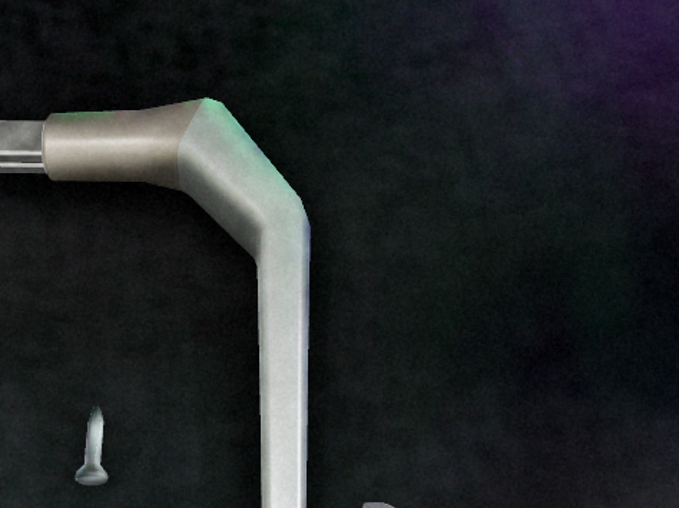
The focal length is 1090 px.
**Question:** Which lies at a shorter distance from the camera: the silver door handle at (228, 193) or the surface at (343, 98)?
[A] the surface at (343, 98) [B] the silver door handle at (228, 193)
**Answer:** B

**Question:** Estimate the distance from the camera to the surface at (504, 355).
[A] 4 centimeters [B] 20 centimeters [C] 42 centimeters [D] 9 centimeters
**Answer:** B

**Question:** the depth at the surface at (79, 294)?
[A] 20 centimeters [B] 10 centimeters
**Answer:** A

**Question:** Where along the depth axis is the surface at (580, 352), counting from the camera?
[A] 37 centimeters [B] 20 centimeters
**Answer:** B

**Question:** From where this photo was taken, how far away is the surface at (304, 365)?
[A] 10 centimeters [B] 33 centimeters [C] 18 centimeters [D] 5 centimeters
**Answer:** C

**Question:** Find the depth of the surface at (60, 281).
[A] 28 centimeters [B] 14 centimeters [C] 20 centimeters [D] 10 centimeters
**Answer:** C

**Question:** Need depth of the surface at (572, 458) from the camera.
[A] 11 centimeters [B] 33 centimeters [C] 19 centimeters [D] 58 centimeters
**Answer:** C

